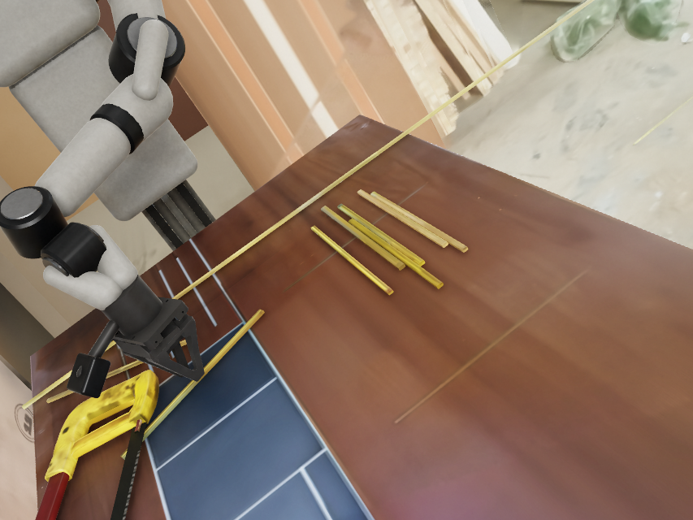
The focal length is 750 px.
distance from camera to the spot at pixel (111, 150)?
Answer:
87.7 centimetres
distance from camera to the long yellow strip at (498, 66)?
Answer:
115.7 centimetres
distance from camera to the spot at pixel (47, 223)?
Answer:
80.6 centimetres
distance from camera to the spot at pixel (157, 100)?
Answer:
92.2 centimetres
